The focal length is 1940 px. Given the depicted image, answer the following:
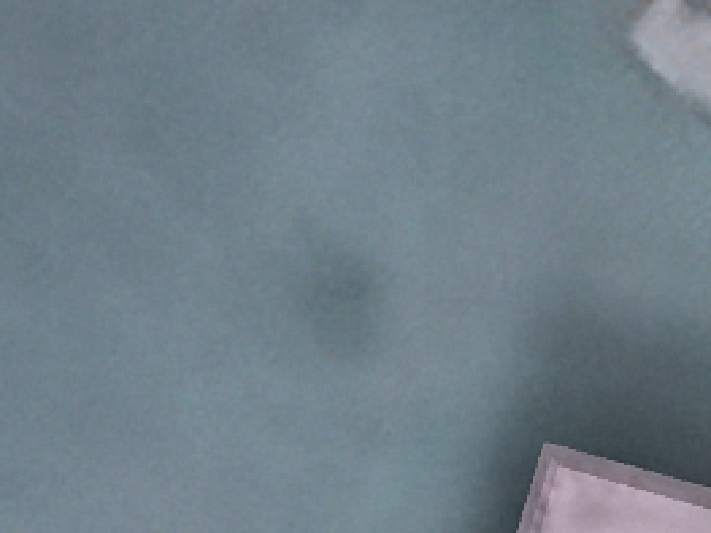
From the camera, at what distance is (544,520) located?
207mm

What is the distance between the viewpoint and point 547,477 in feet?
0.681

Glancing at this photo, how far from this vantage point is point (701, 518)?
0.208 m

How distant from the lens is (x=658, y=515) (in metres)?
0.208
